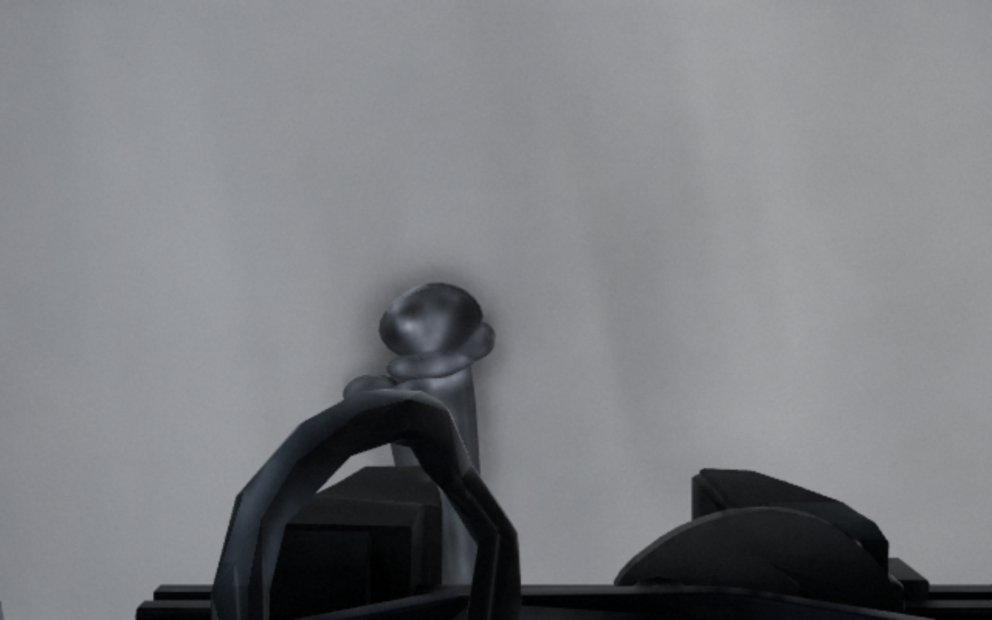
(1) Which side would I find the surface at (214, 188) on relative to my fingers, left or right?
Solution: left
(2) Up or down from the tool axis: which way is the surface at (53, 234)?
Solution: up
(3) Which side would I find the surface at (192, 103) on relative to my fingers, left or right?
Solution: left
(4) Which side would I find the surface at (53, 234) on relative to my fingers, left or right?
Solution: left
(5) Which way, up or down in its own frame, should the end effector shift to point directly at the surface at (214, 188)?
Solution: up
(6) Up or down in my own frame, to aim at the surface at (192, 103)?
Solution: up
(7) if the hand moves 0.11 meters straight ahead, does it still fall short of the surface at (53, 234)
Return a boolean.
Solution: false
